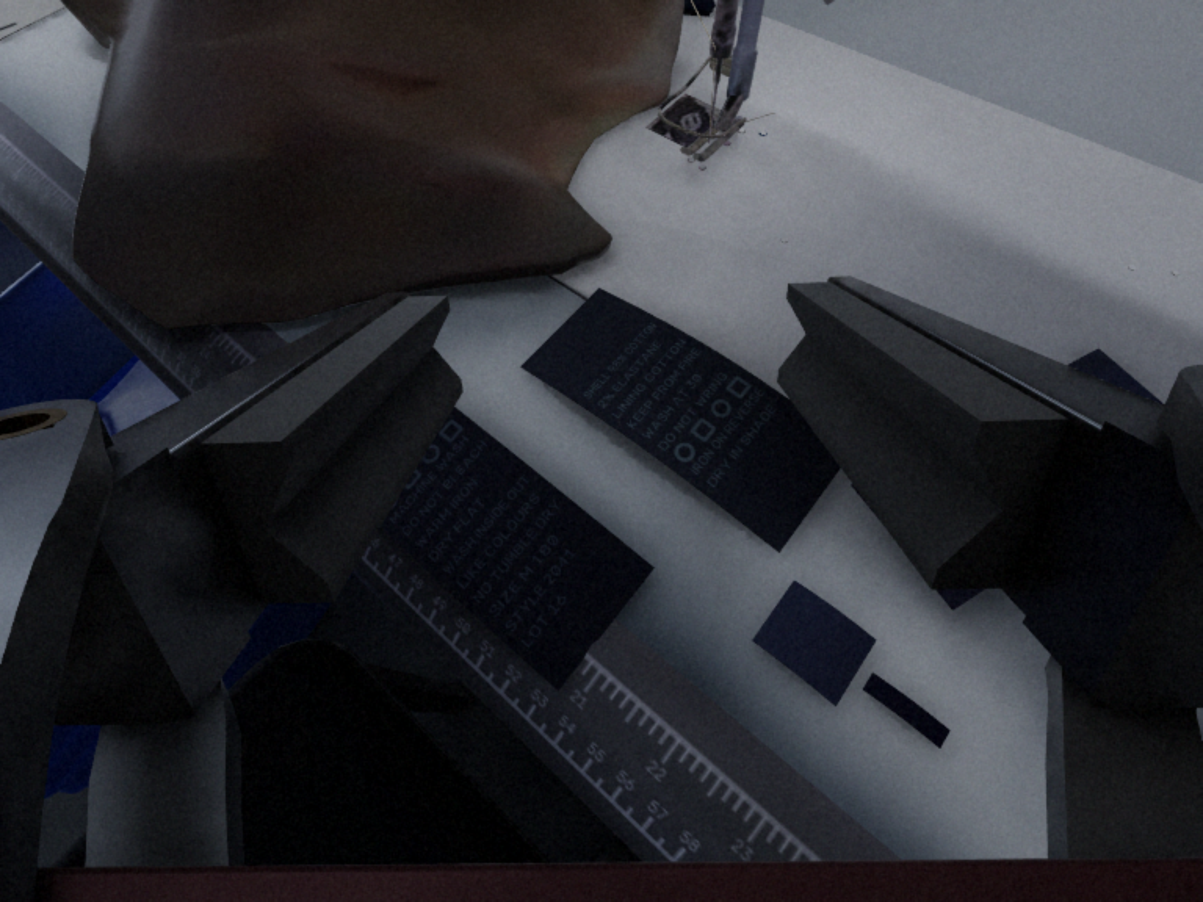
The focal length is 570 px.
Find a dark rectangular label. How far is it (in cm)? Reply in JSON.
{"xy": [472, 489], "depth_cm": 16.2}
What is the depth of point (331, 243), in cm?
20.4
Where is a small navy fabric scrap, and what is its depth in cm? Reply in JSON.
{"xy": [834, 639], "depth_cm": 14.4}
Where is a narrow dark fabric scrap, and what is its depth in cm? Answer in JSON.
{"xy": [904, 710], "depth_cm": 13.6}
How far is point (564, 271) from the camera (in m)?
0.20
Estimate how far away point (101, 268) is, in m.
0.21
